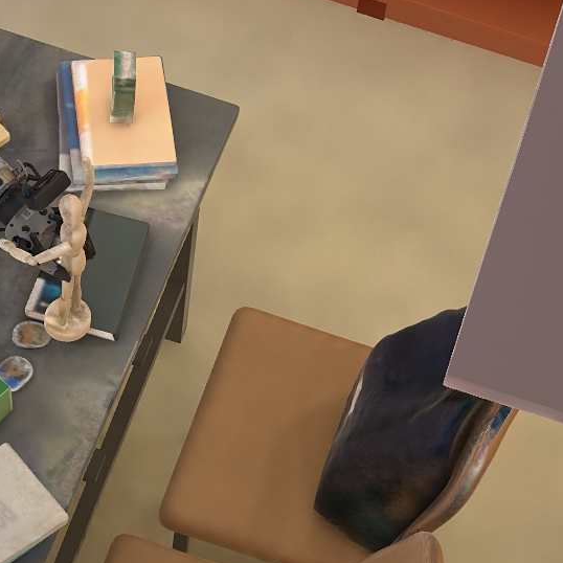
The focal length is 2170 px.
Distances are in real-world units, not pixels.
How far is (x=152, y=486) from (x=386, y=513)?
30.63 inches

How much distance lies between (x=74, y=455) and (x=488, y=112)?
164.8 cm

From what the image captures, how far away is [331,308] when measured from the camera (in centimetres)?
436.0

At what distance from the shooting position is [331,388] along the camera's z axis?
3.759 metres

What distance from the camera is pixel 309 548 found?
360.3 cm

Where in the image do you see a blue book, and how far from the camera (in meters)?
(70, 121), 3.579 meters

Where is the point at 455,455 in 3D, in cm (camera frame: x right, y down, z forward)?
(27.0, 27.0, 336.7)

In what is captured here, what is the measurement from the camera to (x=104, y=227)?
3.496 metres

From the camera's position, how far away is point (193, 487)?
143.31 inches

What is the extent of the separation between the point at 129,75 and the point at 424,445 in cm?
75.2

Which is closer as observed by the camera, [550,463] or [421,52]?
[550,463]

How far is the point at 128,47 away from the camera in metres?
4.640

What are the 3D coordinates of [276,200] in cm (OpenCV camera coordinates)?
(-1.0, -16.7, 447.8)

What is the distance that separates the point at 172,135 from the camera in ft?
11.704

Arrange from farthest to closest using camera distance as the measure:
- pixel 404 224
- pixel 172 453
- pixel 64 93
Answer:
pixel 404 224
pixel 172 453
pixel 64 93

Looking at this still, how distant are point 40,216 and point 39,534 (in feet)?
1.534

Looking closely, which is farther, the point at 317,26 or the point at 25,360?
the point at 317,26

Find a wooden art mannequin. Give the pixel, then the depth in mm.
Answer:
(58,323), 3339 mm

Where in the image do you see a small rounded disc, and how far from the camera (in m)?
[27,332], 3.415 m

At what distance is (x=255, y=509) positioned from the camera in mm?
3631
